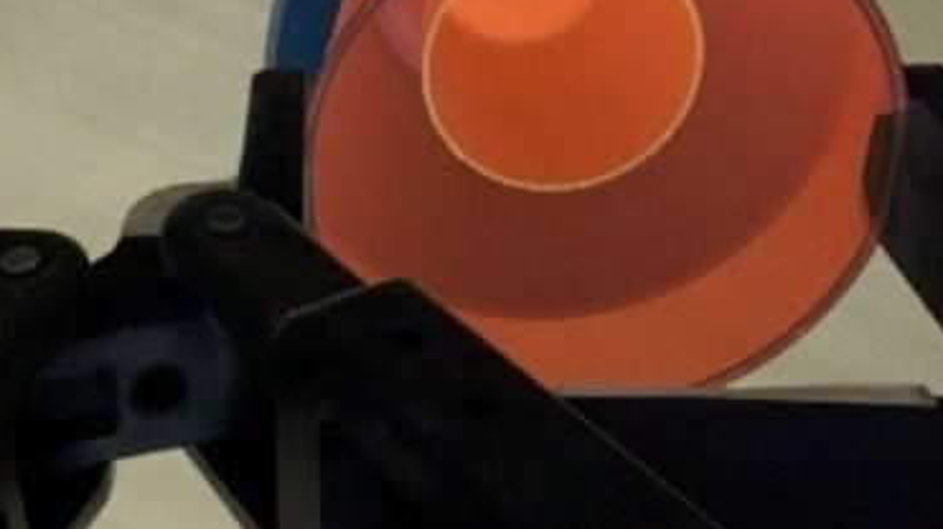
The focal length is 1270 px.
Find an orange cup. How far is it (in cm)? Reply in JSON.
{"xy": [542, 29], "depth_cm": 23.2}
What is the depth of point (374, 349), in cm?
9.2
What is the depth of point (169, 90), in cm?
31.9
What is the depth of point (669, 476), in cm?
9.1
